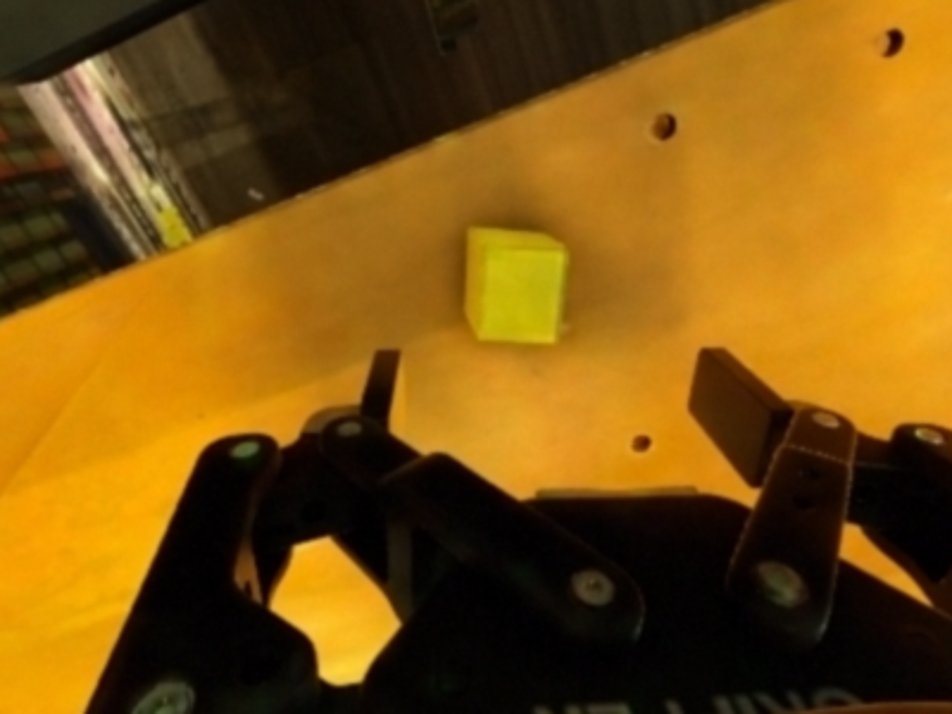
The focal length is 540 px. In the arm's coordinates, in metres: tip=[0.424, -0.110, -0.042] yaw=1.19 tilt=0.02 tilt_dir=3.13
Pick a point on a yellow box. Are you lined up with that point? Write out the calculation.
Yellow box: pixel (524, 267)
Going straight down, the gripper lands at: (531, 332)
Gap right in the image ≈ -0.004 m
Gap up in the image ≈ 0.023 m
Image right, in the arm's axes = (cos(yaw), sin(yaw)) = (cos(1.19), sin(1.19)) = (0.372, 0.928)
Image up, in the arm's axes = (-sin(yaw), cos(yaw)) = (-0.928, 0.372)
Move = gap right × image right + gap up × image up = -0.004 × (0.372, 0.928) + 0.023 × (-0.928, 0.372) = (-0.023, 0.005) m
New position = tip + move = (0.424, -0.110) + (-0.023, 0.005) = (0.401, -0.105) m
Length of the move = √((-0.023)² + 0.005²) = 0.024 m
Lined up (within 0.02 m)? 0.024 ≥ 0.02, so no
